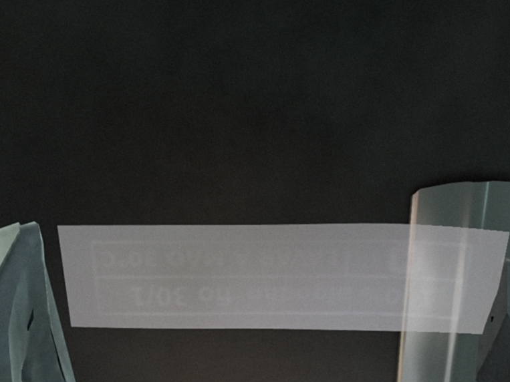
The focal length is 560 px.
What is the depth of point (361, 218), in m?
0.177
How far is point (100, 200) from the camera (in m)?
0.175
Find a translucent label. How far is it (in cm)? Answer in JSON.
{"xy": [361, 279], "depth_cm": 10.9}
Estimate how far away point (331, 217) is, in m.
0.177
